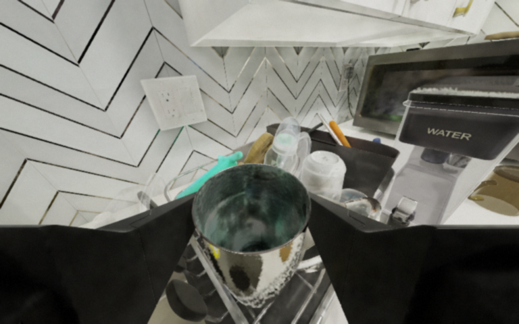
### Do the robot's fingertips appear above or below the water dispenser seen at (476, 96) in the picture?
below

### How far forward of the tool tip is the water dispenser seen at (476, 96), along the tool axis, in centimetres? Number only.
11.3

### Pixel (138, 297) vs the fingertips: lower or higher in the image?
lower

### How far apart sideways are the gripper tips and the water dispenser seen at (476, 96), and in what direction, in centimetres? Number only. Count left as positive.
-28.2

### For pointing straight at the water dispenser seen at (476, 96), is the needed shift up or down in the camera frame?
up

